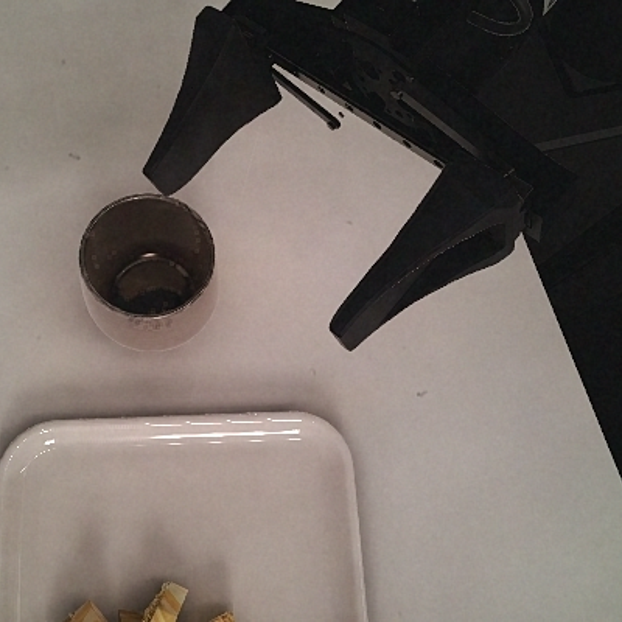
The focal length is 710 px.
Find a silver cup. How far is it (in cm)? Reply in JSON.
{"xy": [160, 244], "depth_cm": 41.4}
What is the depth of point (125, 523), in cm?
38.1
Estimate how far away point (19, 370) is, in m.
0.405
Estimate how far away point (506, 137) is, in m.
0.240
